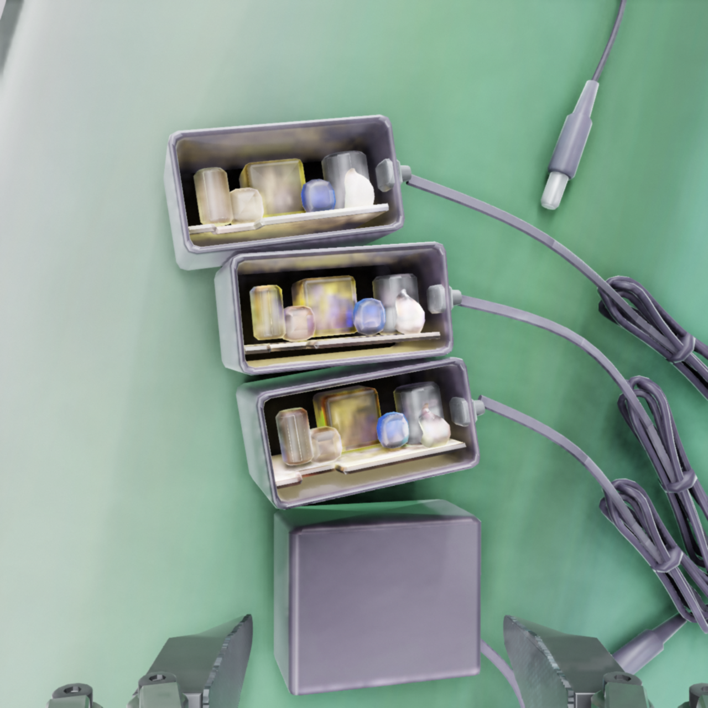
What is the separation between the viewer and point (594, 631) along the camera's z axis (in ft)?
0.782

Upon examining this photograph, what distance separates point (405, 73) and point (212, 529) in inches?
5.31

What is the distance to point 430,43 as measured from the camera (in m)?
0.222

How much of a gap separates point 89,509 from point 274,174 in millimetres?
96

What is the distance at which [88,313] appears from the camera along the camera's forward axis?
200 mm

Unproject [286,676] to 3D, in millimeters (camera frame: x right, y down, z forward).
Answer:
(-16, 77, 191)

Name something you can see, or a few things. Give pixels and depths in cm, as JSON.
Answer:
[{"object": "plug housing", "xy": [381, 597], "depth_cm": 19.2}]

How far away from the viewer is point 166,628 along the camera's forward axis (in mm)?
206

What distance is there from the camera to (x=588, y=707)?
13.8cm

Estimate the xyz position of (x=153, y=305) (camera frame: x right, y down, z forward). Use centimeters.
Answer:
(-5.2, -1.3, 20.4)

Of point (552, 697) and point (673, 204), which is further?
point (673, 204)

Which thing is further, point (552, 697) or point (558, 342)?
point (558, 342)

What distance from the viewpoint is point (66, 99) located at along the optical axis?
0.198m

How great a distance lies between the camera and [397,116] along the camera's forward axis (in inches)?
8.67

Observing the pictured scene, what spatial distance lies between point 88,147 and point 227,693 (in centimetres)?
13.3

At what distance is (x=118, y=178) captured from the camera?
0.661 feet

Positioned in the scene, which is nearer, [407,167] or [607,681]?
[607,681]

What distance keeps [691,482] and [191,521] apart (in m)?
0.140
